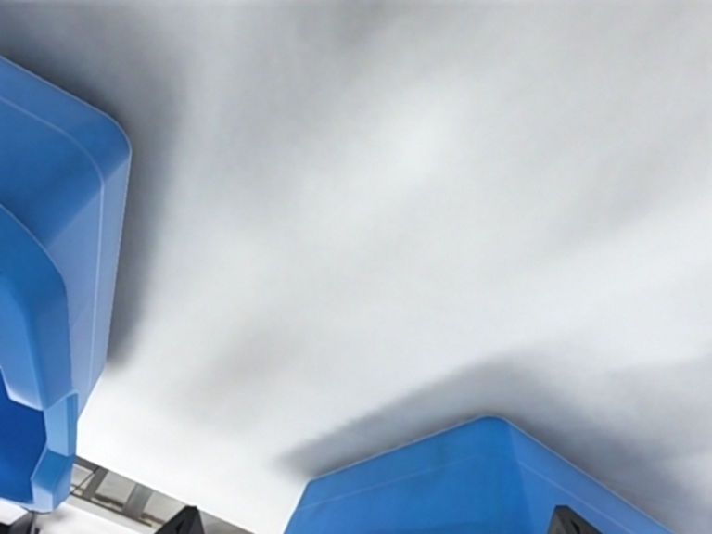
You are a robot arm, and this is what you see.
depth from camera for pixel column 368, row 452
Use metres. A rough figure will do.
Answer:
The depth is 0.27 m.
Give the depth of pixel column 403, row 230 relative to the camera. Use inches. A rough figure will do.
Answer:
Somewhere near 6 in.
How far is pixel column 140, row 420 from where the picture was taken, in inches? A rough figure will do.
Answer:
Looks like 12 in.
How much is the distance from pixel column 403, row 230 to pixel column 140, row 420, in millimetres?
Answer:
Estimated: 280 mm.
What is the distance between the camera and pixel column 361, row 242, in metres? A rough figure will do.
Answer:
I'd estimate 0.15 m.
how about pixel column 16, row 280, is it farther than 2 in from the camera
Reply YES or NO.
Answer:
YES
